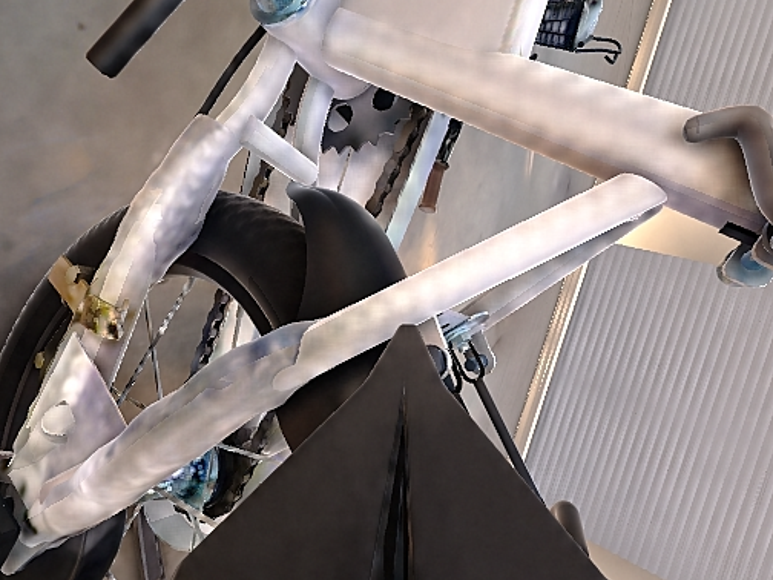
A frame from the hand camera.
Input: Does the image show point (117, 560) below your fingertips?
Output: Yes.
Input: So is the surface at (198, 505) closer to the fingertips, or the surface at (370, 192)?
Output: The surface at (370, 192).
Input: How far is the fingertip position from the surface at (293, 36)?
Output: Approximately 7.1 in.
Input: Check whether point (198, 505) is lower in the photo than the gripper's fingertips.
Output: Yes.
